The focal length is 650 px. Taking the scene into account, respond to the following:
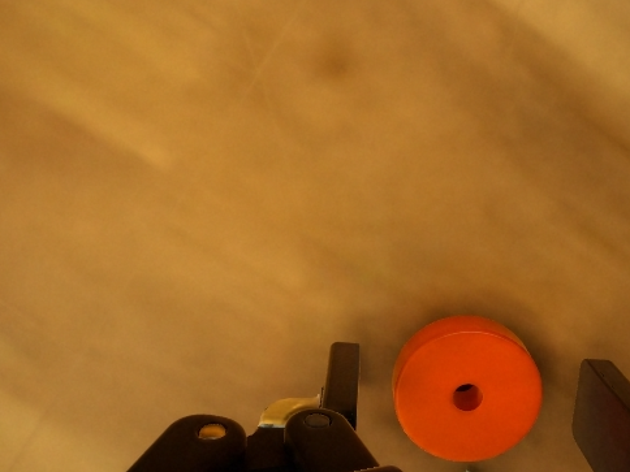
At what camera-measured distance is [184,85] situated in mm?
155

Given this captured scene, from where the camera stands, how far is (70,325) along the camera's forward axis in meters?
0.173

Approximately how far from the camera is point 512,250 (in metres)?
0.162

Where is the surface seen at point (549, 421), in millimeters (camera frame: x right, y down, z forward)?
(63, 50, 174)

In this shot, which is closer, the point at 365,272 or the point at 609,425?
the point at 609,425

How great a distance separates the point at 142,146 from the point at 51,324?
0.054 meters

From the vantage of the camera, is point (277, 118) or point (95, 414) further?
point (95, 414)

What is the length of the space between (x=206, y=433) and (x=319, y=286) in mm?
61

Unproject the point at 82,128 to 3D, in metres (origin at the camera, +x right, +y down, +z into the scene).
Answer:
(-0.056, -0.026, 0.159)

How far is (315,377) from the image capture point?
174 millimetres

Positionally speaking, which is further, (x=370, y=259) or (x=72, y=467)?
(x=72, y=467)

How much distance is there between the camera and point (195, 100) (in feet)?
0.512

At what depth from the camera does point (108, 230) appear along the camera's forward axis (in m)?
0.166

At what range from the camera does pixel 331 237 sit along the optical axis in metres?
0.163

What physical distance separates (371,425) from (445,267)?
4.9 centimetres

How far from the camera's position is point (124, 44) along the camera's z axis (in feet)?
0.503

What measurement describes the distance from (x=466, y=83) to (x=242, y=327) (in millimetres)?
83

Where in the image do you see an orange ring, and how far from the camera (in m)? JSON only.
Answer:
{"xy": [493, 358], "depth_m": 0.158}
